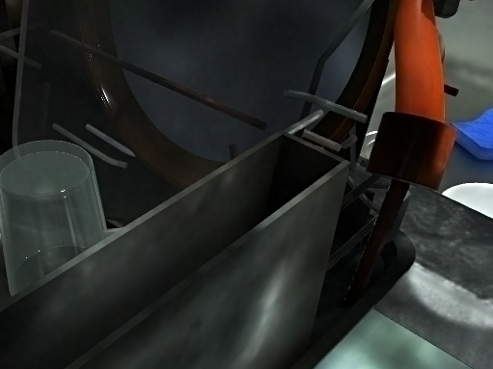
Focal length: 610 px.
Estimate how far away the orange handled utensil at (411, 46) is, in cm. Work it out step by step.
Actual span ≈ 2.2 cm
Edges: (394, 46), (438, 46)
Apparent span = 438 - 394 = 44 px
Distance from the camera = focal length × actual span / apparent span = 610 × 2.2 / 44 = 30.5 cm
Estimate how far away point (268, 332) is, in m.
0.288
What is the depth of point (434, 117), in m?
0.303
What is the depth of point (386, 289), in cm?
38.2
